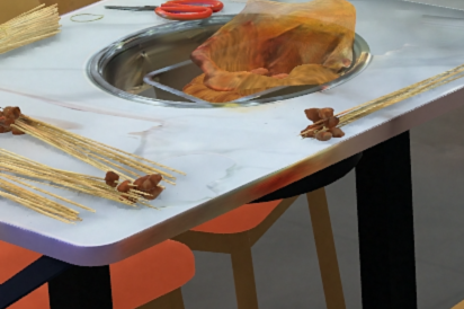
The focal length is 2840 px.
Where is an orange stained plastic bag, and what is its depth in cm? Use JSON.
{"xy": [326, 38], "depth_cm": 398.5}
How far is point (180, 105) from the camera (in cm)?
381.1
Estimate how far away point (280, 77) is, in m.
3.96
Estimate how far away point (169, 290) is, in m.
4.11
